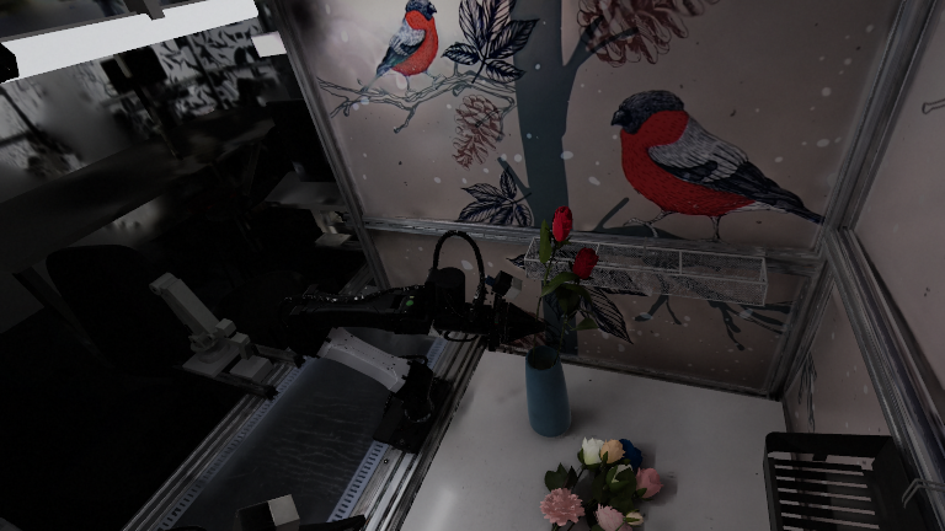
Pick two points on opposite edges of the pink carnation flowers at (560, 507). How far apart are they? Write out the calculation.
Physical span ≈ 6.9 cm
Opposite edges: (546, 513), (580, 499)
Span in pixels = √((580 − 546)² + (513 − 499)²) = 37 px
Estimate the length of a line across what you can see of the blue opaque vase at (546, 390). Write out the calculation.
Physical span ≈ 8.3 cm
Opposite edges: (526, 393), (566, 389)
Span in pixels = √((566 − 526)² + (393 − 389)²) = 40 px
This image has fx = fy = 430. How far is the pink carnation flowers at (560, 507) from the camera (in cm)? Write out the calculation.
Depth = focal length × physical span / span in pixels = 430 × 6.9 / 37 = 80.2 cm
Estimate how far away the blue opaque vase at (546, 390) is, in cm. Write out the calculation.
Depth = focal length × physical span / span in pixels = 430 × 8.3 / 40 = 89.2 cm
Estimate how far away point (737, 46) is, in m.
0.653
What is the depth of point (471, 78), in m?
0.840
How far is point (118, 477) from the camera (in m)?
1.449
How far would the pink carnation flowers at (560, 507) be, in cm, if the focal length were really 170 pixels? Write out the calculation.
Depth = focal length × physical span / span in pixels = 170 × 6.9 / 37 = 31.7 cm
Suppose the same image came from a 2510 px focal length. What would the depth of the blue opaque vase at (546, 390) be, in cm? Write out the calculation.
Depth = focal length × physical span / span in pixels = 2510 × 8.3 / 40 = 520.8 cm
